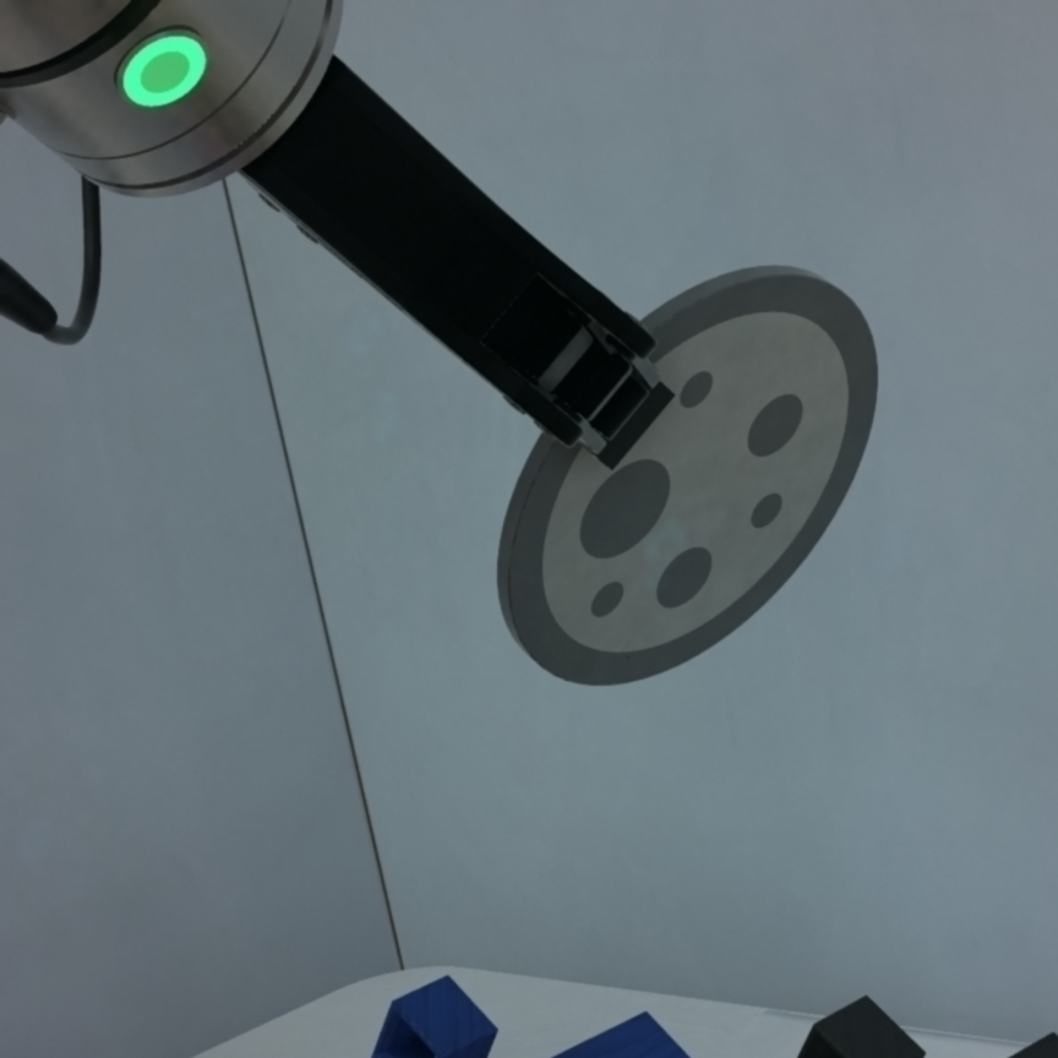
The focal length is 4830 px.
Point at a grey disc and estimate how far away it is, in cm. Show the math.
Pixel: (563, 565)
Endpoints: (531, 657), (849, 296)
Apparent size = √((849 - 531)² + (657 - 296)²) = 481 px
Actual size ≈ 9.2 cm
Depth = focal length · actual size / apparent size = 4830 · 9.2 / 481 = 92.4 cm
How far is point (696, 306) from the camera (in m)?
0.892
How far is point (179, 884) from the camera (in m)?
1.391
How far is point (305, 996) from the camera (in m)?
1.423
